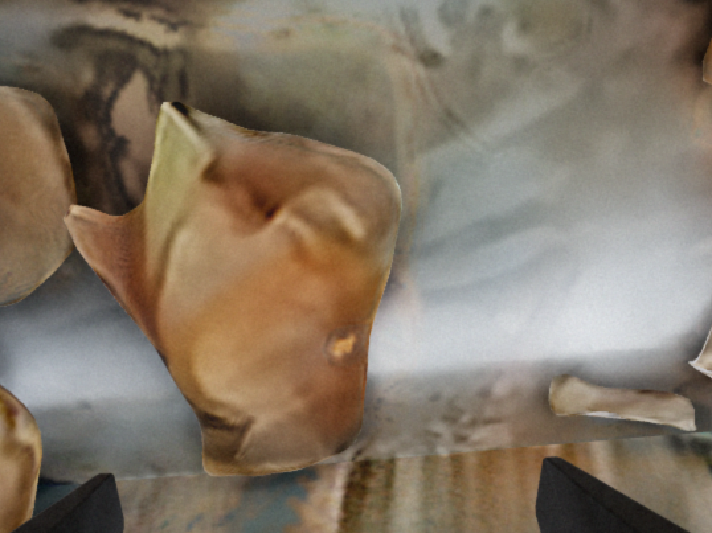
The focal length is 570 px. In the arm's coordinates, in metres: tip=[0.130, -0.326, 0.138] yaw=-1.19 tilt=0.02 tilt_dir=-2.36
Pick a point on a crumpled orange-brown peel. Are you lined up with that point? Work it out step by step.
Crumpled orange-brown peel: pixel (242, 341)
Where the gripper would land: (319, 321)
Error right in the picture ≈ -0.023 m
Error up in the picture ≈ 0.003 m
Picture right, in the arm's axes = (cos(yaw), sin(yaw)) = (cos(-1.19), sin(-1.19)) = (0.372, -0.928)
Picture up, in the arm's axes = (-sin(yaw), cos(yaw)) = (0.928, 0.372)
Move = error right · picture right + error up · picture up = -0.023 · (0.372, -0.928) + 0.003 · (0.928, 0.372) = (-0.006, 0.022) m
New position = tip + move = (0.130, -0.326) + (-0.006, 0.022) = (0.124, -0.304) m
Distance to move = √((-0.006)² + 0.022²) = 0.023 m
Lined up (within 0.02 m)? 0.023 ≥ 0.02, so no
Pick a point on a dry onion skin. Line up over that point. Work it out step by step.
Dry onion skin: pixel (590, 397)
Where the gripper would land: (319, 321)
Error right in the picture ≈ 0.088 m
Error up in the picture ≈ -0.031 m
Picture right, in the arm's axes = (cos(yaw), sin(yaw)) = (cos(-1.19), sin(-1.19)) = (0.372, -0.928)
Picture up, in the arm's axes = (-sin(yaw), cos(yaw)) = (0.928, 0.372)
Move = error right · picture right + error up · picture up = 0.088 · (0.372, -0.928) + (-0.031) · (0.928, 0.372) = (0.004, -0.093) m
New position = tip + move = (0.130, -0.326) + (0.004, -0.093) = (0.134, -0.419) m
Distance to move = √(0.004² + (-0.093)²) = 0.093 m
Lined up already (within 0.02 m)? 0.093 ≥ 0.02, so no
